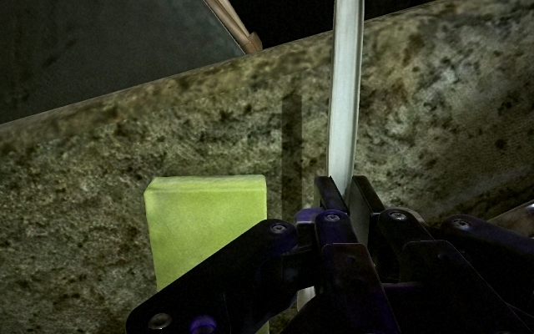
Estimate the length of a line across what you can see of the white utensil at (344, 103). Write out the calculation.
True size ≈ 1.2 cm
Opposite edges: (328, 103), (358, 104)
Size in the image = √((358 − 328)² + (104 − 103)²) = 30 px
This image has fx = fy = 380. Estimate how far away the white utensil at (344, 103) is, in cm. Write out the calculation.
Depth = focal length × true size ÷ size in the image = 380 × 1.2 ÷ 30 = 15.2 cm
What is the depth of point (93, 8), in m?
0.491
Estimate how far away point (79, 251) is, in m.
0.248
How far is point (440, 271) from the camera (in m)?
0.090
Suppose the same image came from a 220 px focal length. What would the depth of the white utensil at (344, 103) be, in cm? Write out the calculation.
Depth = focal length × true size ÷ size in the image = 220 × 1.2 ÷ 30 = 8.8 cm
